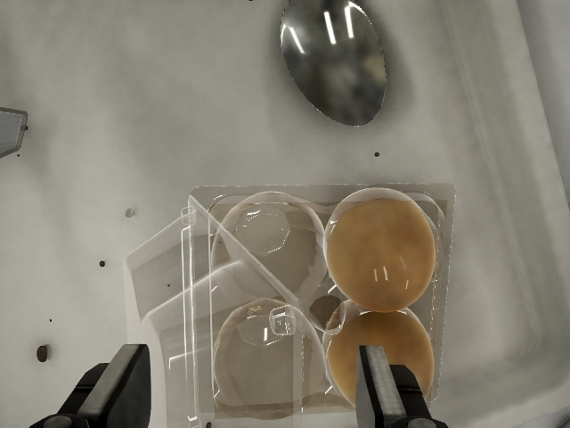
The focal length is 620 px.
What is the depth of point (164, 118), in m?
0.273
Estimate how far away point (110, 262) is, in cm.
28.8
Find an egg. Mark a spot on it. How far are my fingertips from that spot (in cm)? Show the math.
Where the fingertips would meet: pixel (254, 373), depth ≈ 17.1 cm
Egg: pixel (380, 233), depth ≈ 23.6 cm
Forward = object depth - fingertip depth = 23.6 - 17.1 = 6.5 cm
Right of the fingertips ≈ 4.5 cm
Down from the fingertips ≈ -3.6 cm
Distance = √(forward² + right² + down²) = √(6.5² + 4.5² + (-3.6)²) = 8.7 cm
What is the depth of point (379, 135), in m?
0.286
